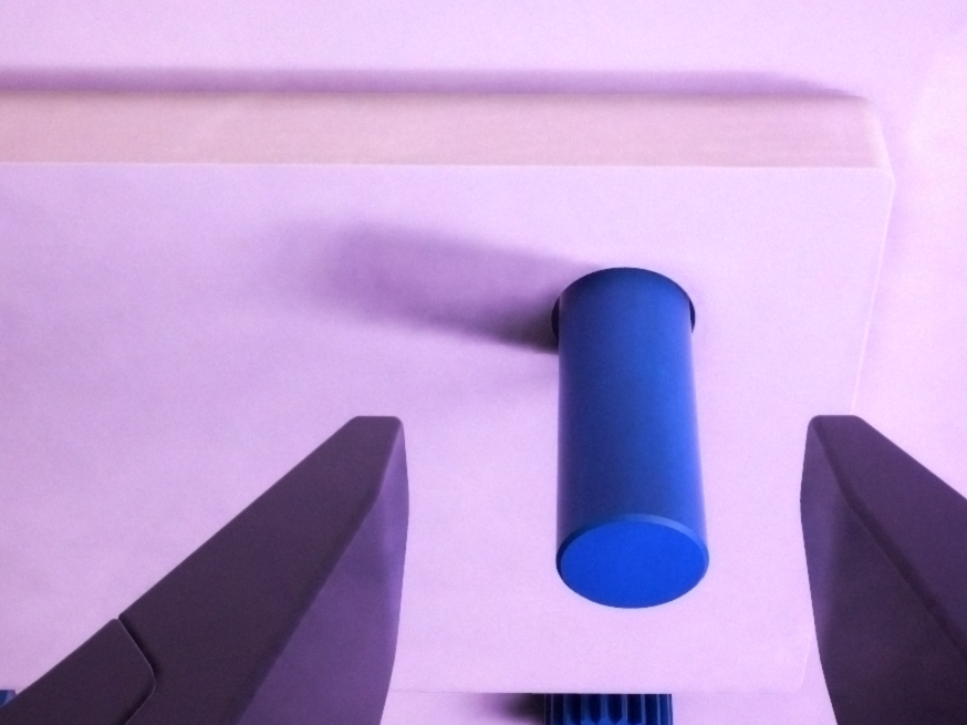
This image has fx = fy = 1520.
### Going 20 mm along the direction the fingers point: short of the blue cylinder peg still? (yes/no)
yes

### Is pixel (406, 427) sitting left or right of the fingertips?
left

### How far ahead of your fingertips is pixel (406, 427), counting only the way the gripper faces?
~55 mm

### Pixel (593, 133) — depth?
~173 mm

